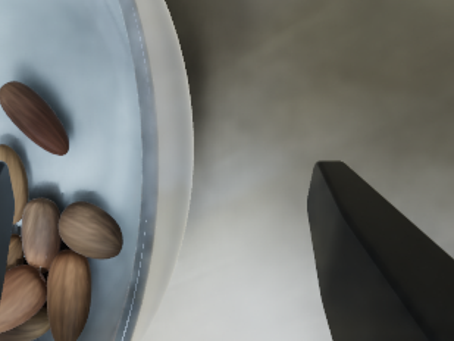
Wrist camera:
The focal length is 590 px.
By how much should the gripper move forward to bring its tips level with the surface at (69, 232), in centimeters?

Something like 3.9 cm.

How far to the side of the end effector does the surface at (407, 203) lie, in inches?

About 2.4 in right.

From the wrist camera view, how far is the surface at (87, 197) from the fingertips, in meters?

Roughly 0.075 m.

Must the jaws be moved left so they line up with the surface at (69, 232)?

yes

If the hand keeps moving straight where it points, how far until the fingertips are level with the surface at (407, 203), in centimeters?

It's 3.4 cm.

